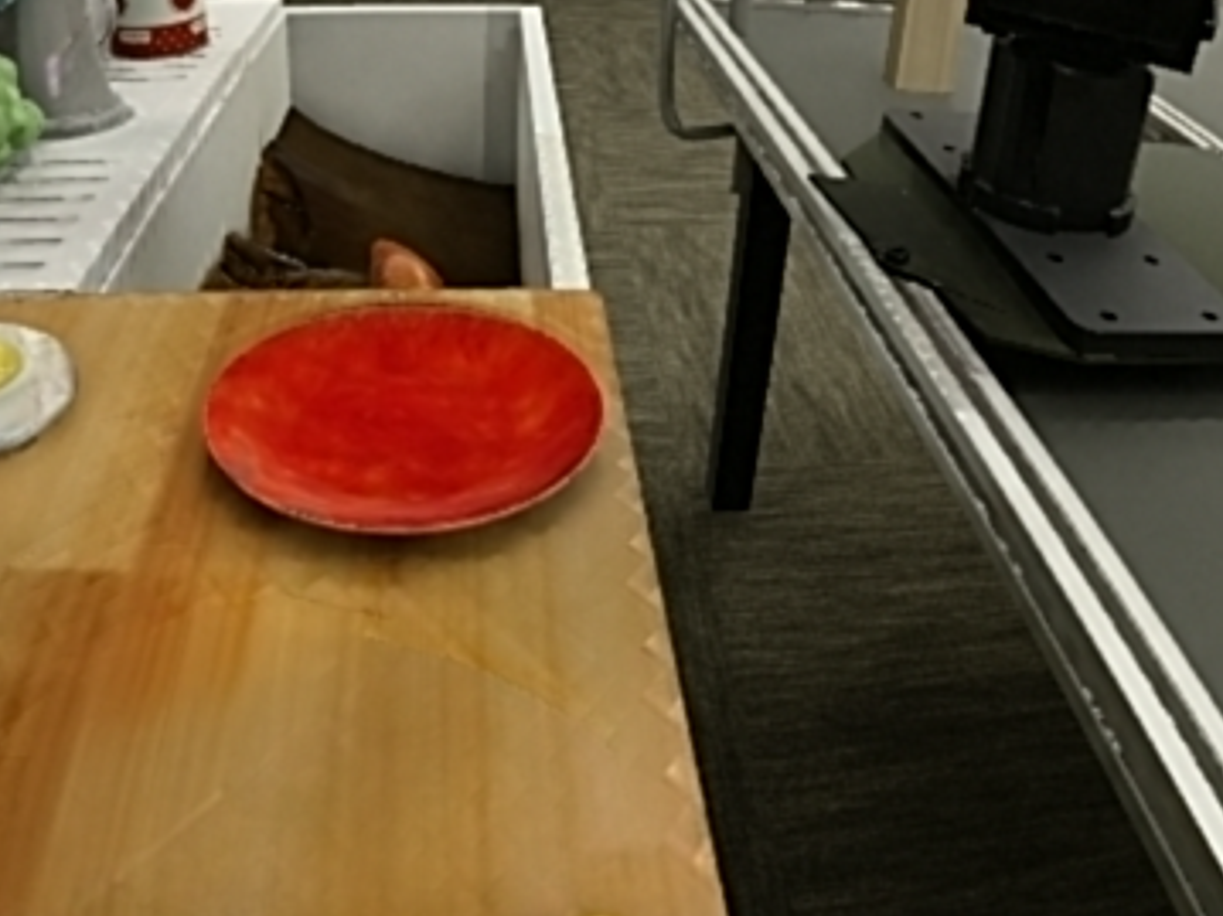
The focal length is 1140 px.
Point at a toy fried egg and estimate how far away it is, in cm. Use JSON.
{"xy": [1, 406], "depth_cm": 26.0}
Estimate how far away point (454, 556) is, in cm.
23.8
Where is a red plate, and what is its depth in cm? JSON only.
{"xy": [352, 444], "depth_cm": 26.7}
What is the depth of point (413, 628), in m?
0.219
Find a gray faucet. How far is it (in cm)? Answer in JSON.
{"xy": [52, 76], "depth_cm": 42.5}
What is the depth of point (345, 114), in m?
0.700
